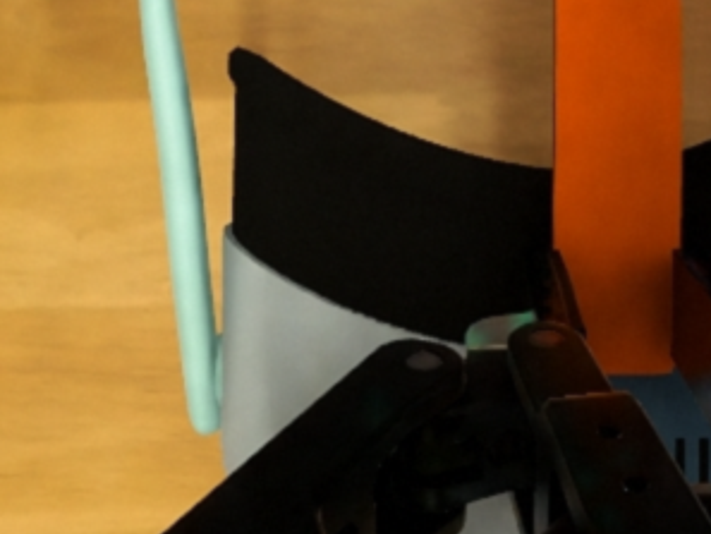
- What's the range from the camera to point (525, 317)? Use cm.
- 14cm.
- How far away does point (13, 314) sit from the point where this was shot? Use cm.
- 33cm.
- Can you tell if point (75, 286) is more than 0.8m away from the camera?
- Nope.
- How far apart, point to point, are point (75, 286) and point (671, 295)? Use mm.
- 238mm.
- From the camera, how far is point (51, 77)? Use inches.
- 13in.
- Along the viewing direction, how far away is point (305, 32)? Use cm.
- 31cm.
